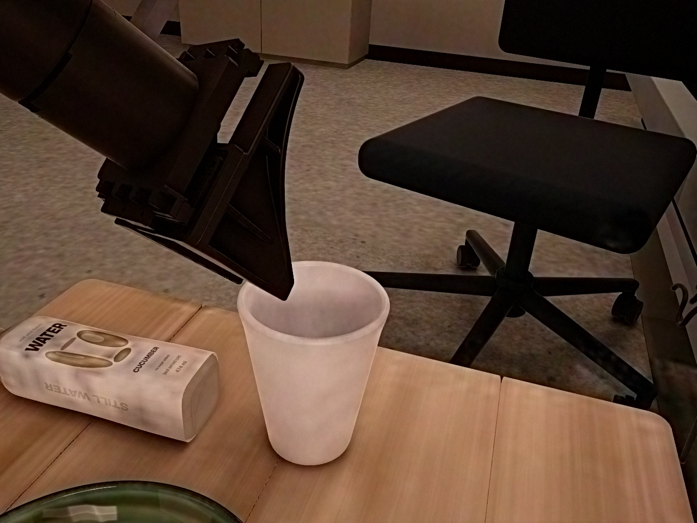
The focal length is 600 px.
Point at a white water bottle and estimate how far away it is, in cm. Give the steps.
Position in the image: (189, 385)
Endpoints: (98, 416), (117, 332)
Size in pixels = √((117 − 98)² + (416 − 332)²) = 86 px
Actual size ≈ 6.6 cm
Depth = focal length × actual size ÷ size in pixels = 600 × 6.6 ÷ 86 = 46.0 cm
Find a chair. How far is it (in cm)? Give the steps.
Position in the image: (617, 168)
Endpoints: (358, 154), (668, 204)
Size in pixels = √((668 − 358)² + (204 − 154)²) = 314 px
Actual size ≈ 50.1 cm
Depth = focal length × actual size ÷ size in pixels = 600 × 50.1 ÷ 314 = 95.7 cm
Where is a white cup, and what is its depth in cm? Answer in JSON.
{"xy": [307, 345], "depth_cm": 36.9}
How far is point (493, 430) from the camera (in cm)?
49.5
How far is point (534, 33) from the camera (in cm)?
132.8
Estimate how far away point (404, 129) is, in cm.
112.6
